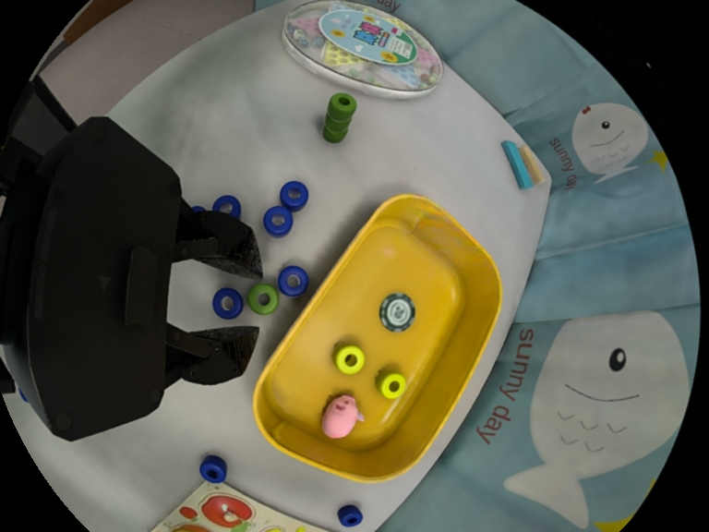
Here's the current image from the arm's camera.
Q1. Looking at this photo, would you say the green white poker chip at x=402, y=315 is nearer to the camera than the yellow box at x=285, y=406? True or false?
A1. False.

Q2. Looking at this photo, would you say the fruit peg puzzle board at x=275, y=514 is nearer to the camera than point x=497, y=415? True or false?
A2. True.

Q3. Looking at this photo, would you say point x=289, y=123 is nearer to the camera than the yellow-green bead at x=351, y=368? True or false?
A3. False.

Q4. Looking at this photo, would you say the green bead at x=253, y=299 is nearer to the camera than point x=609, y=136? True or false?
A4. True.

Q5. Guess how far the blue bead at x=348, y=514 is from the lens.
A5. 7.6 inches.

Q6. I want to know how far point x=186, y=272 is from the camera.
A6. 8.1 inches.

